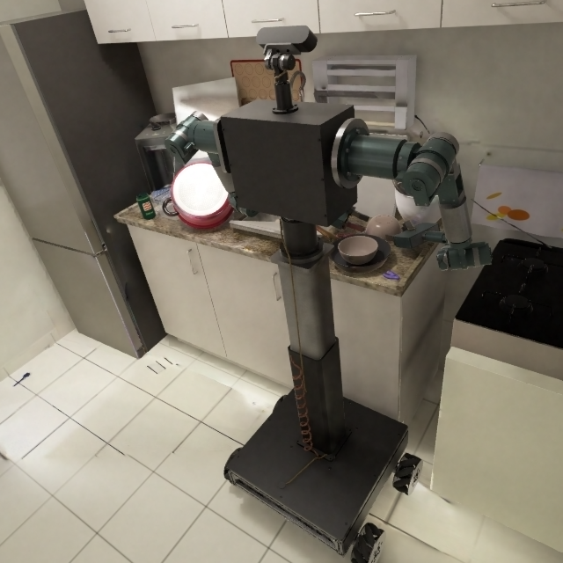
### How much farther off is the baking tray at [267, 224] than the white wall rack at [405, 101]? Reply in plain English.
Seen from the camera, the baking tray at [267, 224] lies further off than the white wall rack at [405, 101] by about 0.42 metres.

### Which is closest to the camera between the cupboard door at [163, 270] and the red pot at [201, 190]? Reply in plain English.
Of the cupboard door at [163, 270] and the red pot at [201, 190], the camera is closer to the red pot.

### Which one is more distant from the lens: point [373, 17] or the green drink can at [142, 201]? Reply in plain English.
Comparing the green drink can at [142, 201] and point [373, 17], the more distant object is the green drink can at [142, 201].

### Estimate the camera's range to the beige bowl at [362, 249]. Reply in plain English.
From the lens, the beige bowl at [362, 249] is about 1.81 metres away.

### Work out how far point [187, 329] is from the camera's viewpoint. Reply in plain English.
Measured from the camera, point [187, 329] is 2.70 metres away.

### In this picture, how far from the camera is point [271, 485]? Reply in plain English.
In this image, the depth of point [271, 485] is roughly 1.82 metres.

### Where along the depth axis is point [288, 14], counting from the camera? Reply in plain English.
The z-distance from the camera to point [288, 14] is 1.57 metres.

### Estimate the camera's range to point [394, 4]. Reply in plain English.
The z-distance from the camera to point [394, 4] is 1.37 metres.

